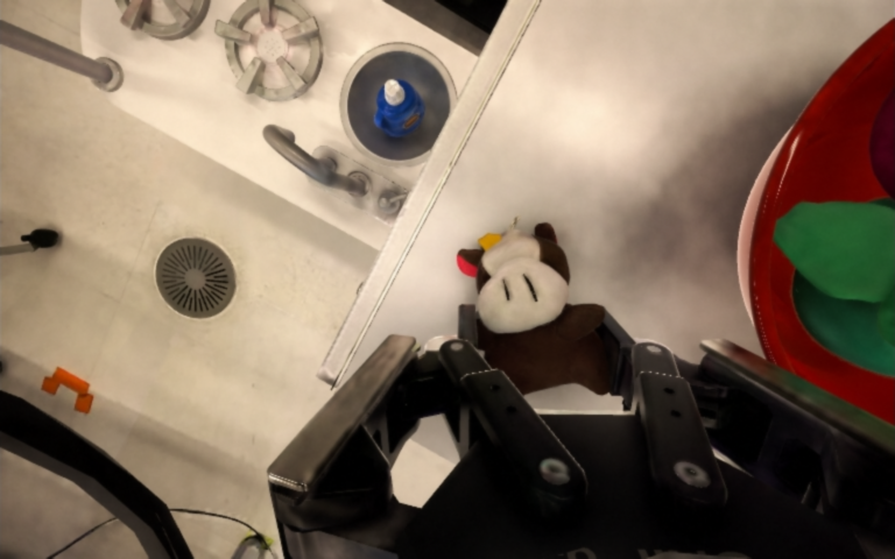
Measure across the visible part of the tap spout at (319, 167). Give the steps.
Physical size ~ 13.6 cm
Edges: (264, 128), (356, 194)
Size in the image = sqrt((356 - 264)**2 + (194 - 128)**2) = 113 px
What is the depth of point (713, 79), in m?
0.156
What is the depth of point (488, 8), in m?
0.819
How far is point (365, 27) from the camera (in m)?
0.505
